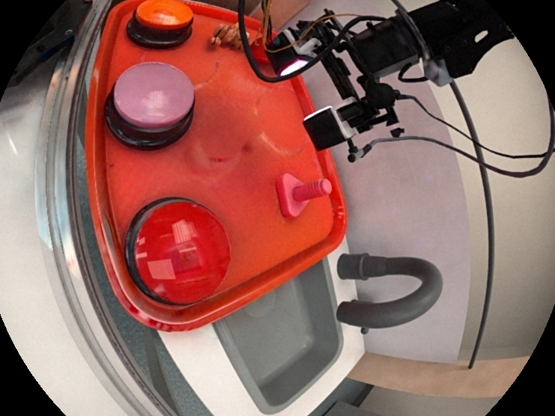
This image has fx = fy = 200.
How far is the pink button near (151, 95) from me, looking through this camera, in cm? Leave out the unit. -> 11.5
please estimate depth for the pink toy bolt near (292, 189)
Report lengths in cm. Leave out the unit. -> 22.8
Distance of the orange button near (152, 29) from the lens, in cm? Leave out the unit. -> 12.6
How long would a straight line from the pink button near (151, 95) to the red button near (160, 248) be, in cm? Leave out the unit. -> 11.1
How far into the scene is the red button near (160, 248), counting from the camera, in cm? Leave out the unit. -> 11.1
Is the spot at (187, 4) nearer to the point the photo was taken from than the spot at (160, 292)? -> no
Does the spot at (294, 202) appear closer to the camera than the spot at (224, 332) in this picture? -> no
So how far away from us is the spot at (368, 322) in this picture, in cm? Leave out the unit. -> 14.7
